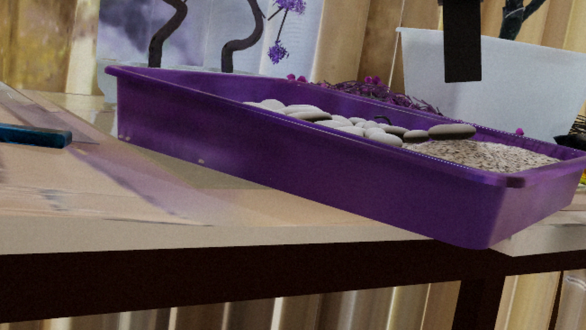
The flat grey strip located at (6, 95) or the spot at (397, 222): which one is nearer the camera?
the spot at (397, 222)

what depth is the oval white pebble located at (441, 133) at
47.2 centimeters

Report the depth value at the spot at (474, 226).
32.6 centimeters

